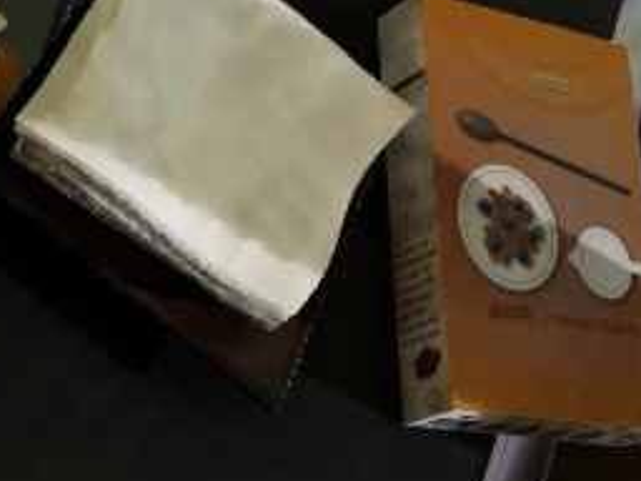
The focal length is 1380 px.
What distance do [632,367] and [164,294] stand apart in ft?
1.130

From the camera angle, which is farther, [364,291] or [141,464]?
[364,291]

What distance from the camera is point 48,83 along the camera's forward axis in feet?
2.311

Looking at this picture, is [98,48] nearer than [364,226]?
Yes

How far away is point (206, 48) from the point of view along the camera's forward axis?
0.763 meters

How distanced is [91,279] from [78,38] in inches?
5.51

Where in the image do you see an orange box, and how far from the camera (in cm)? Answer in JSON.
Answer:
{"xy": [574, 336], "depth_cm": 91.3}

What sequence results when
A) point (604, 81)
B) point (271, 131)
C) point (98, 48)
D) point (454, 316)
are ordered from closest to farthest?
point (98, 48) → point (271, 131) → point (454, 316) → point (604, 81)

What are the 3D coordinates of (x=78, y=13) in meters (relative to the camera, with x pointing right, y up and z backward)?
(-0.138, 0.130, -0.780)

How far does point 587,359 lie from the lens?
91.2cm

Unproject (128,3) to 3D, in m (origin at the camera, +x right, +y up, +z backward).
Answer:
(-0.104, 0.129, -0.744)

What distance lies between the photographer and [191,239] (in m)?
0.718

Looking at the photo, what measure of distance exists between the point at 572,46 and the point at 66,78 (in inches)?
16.77

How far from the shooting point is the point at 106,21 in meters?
0.734

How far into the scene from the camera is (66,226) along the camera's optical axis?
734 mm

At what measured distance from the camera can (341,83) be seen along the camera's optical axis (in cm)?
81.7

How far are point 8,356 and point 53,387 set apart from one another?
0.030m

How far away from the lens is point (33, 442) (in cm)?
72.8
